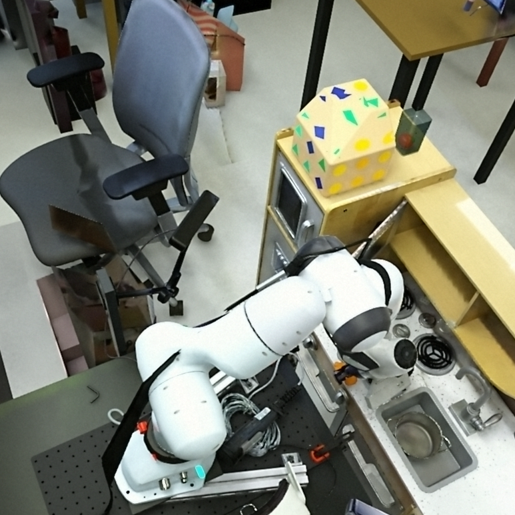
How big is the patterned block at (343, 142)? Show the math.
Actual size ~ 24.5 cm
Edges: (326, 87), (358, 187)
Size in pixels = sqrt((358 - 326)**2 + (187 - 87)**2) = 105 px
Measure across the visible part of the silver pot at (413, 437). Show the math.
Actual size ~ 13.5 cm
Edges: (405, 413), (432, 456)
Size in pixels = sqrt((432 - 405)**2 + (456 - 413)**2) = 51 px
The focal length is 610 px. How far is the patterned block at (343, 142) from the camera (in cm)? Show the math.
Distance from the camera = focal length * actual size / size in pixels = 610 * 24.5 / 105 = 142.3 cm
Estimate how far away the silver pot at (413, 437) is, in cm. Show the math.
Distance from the camera = focal length * actual size / size in pixels = 610 * 13.5 / 51 = 161.5 cm
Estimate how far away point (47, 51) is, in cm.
253.8
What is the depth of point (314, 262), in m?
1.025
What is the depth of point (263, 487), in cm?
131.5
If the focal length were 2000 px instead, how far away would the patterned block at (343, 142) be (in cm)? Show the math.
Distance from the camera = focal length * actual size / size in pixels = 2000 * 24.5 / 105 = 466.7 cm
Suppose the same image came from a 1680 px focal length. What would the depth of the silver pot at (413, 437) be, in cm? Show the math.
Distance from the camera = focal length * actual size / size in pixels = 1680 * 13.5 / 51 = 444.7 cm
